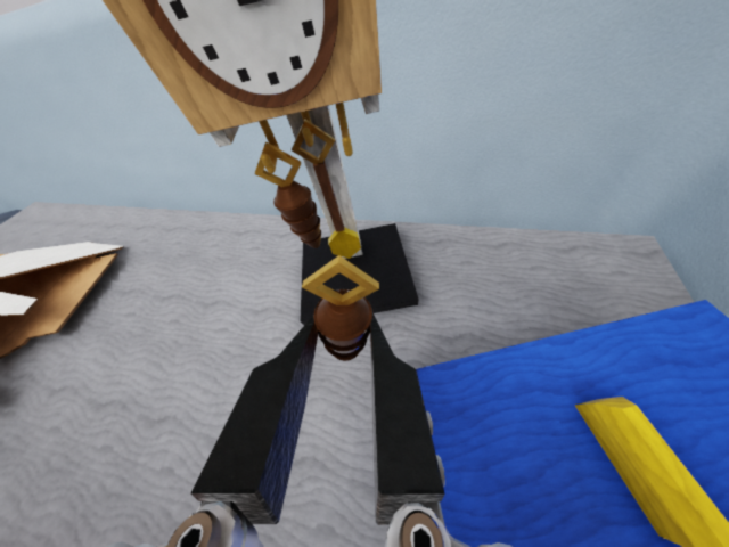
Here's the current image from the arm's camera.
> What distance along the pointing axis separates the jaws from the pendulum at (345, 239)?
Still 99 mm.
